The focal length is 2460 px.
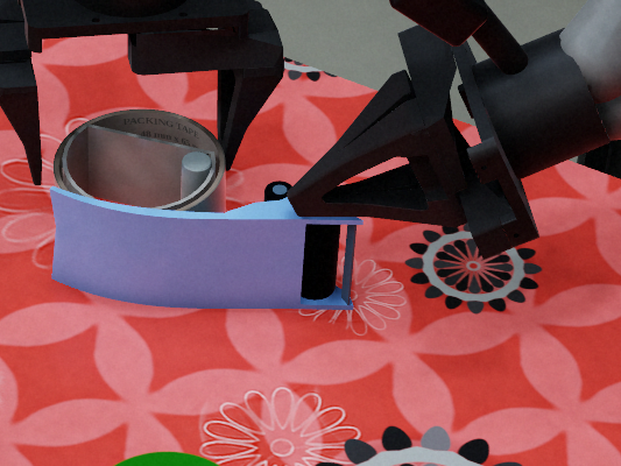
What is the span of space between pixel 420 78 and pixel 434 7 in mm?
70

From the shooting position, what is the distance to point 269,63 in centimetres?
114.4

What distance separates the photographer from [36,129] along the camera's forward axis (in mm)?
1150

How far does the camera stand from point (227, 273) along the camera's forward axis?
1.163 meters

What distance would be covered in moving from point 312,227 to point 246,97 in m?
0.069

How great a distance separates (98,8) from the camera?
1.123 metres

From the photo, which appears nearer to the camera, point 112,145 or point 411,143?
point 411,143

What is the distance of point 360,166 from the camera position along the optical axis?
1117mm

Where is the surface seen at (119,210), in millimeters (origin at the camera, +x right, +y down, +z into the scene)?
(-88, -11, 1140)

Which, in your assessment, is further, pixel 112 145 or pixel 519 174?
pixel 112 145

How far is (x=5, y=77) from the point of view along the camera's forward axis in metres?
1.130

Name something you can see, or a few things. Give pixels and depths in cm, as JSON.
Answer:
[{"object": "blue tape dispenser", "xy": [162, 265], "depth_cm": 115.9}]

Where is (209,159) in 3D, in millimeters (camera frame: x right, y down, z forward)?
(-49, -35, 1181)

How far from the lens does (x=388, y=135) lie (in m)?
1.103

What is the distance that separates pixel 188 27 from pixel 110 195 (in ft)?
0.432

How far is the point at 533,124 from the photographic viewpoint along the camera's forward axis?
3.598ft

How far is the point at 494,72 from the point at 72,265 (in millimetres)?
225
